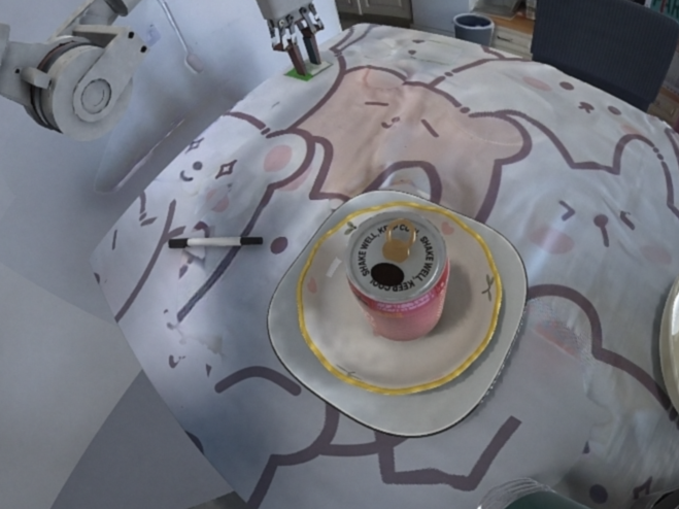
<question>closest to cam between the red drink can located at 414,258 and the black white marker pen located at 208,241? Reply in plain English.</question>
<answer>Going with the red drink can.</answer>
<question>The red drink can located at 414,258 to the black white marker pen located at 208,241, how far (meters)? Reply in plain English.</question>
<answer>I get 0.261 metres.</answer>
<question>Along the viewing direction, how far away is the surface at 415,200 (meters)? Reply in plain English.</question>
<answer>The camera is 0.283 metres from the surface at 415,200.</answer>
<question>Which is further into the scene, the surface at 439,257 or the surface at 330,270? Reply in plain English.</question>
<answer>The surface at 330,270 is deeper.</answer>
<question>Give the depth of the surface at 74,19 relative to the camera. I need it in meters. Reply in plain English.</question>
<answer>It's about 0.162 metres away.</answer>
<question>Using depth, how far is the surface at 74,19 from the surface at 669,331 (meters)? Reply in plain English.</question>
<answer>Roughly 0.560 metres in a straight line.</answer>
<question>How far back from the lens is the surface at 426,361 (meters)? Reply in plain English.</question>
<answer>Somewhere near 0.228 metres.</answer>
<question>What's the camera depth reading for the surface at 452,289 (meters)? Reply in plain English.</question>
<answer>The camera is 0.250 metres from the surface at 452,289.</answer>
